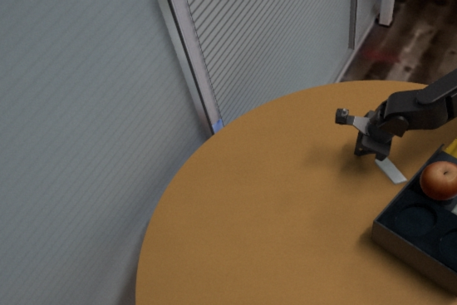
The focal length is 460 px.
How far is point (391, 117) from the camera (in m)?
0.92
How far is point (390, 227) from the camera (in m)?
0.91
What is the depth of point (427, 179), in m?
0.90
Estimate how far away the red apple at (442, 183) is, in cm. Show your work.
Actual span ~ 7.7 cm
Edges: (442, 161), (442, 200)
Span in the image = 200 - 161 = 39 px
Distance from the camera = focal length * actual span / span in the image = 460 * 7.7 / 39 = 90.8 cm
